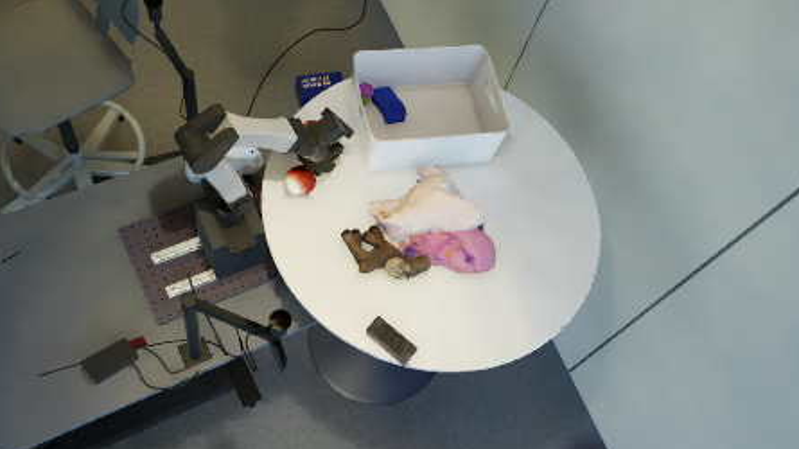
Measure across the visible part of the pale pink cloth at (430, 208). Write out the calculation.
Physical size ≈ 22.4 cm
Edges: (389, 237), (459, 190)
Apparent size = √((459 - 389)² + (237 - 190)²) = 84 px
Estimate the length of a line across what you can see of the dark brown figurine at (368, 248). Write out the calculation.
Physical size ≈ 21.2 cm
Edges: (341, 232), (413, 276)
Apparent size = √((413 - 341)² + (276 - 232)²) = 84 px
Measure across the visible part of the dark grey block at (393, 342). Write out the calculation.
Physical size ≈ 12.4 cm
Edges: (371, 323), (410, 357)
Apparent size = √((410 - 371)² + (357 - 323)²) = 52 px
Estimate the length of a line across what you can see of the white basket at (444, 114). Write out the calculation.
Physical size ≈ 40.2 cm
Edges: (354, 112), (502, 99)
Apparent size = √((502 - 354)² + (112 - 99)²) = 149 px
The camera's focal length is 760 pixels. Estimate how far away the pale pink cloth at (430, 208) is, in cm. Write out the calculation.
Depth = focal length × physical size / apparent size = 760 × 22.4 / 84 = 202.7 cm
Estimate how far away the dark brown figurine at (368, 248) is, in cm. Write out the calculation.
Depth = focal length × physical size / apparent size = 760 × 21.2 / 84 = 191.8 cm
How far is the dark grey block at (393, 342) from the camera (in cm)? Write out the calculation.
Depth = focal length × physical size / apparent size = 760 × 12.4 / 52 = 181.2 cm
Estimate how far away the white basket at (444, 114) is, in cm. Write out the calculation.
Depth = focal length × physical size / apparent size = 760 × 40.2 / 149 = 205.0 cm
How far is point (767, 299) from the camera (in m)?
1.982
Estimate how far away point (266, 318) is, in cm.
204.6
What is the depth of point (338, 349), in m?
2.946
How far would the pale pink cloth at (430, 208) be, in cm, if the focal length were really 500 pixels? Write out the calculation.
Depth = focal length × physical size / apparent size = 500 × 22.4 / 84 = 133.3 cm
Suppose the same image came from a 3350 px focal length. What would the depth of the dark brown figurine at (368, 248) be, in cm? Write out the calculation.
Depth = focal length × physical size / apparent size = 3350 × 21.2 / 84 = 845.5 cm
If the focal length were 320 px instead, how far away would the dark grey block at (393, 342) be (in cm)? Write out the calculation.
Depth = focal length × physical size / apparent size = 320 × 12.4 / 52 = 76.3 cm
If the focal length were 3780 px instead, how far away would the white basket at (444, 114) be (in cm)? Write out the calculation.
Depth = focal length × physical size / apparent size = 3780 × 40.2 / 149 = 1019.8 cm
